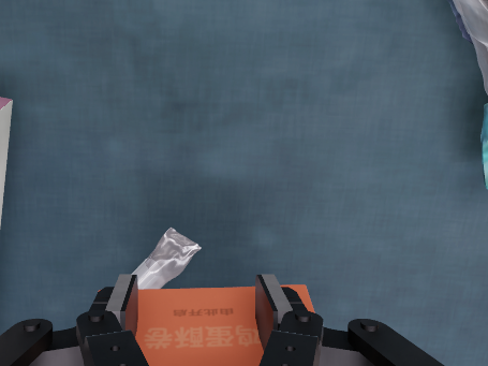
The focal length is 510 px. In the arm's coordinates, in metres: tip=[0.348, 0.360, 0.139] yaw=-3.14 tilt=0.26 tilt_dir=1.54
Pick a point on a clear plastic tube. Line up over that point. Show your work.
Clear plastic tube: at (166, 263)
Spot straight below the gripper: (195, 206)
Error right in the image ≈ -0.014 m
Error up in the image ≈ -0.028 m
Image right, in the arm's axes = (cos(yaw), sin(yaw)) = (cos(-3.14), sin(-3.14)) = (-1.000, -0.002)
Image up, in the arm's axes = (-sin(yaw), cos(yaw)) = (0.002, -1.000)
Move = error right × image right + error up × image up = -0.014 × (-1.000, -0.002) + (-0.028) × (0.002, -1.000) = (0.014, 0.028) m
Target = tip + move = (0.348, 0.360) + (0.014, 0.028) = (0.362, 0.388) m
Distance to move = √(0.014² + 0.028²) = 0.031 m
Lined up already (within 0.02 m)? 0.031 ≥ 0.02, so no
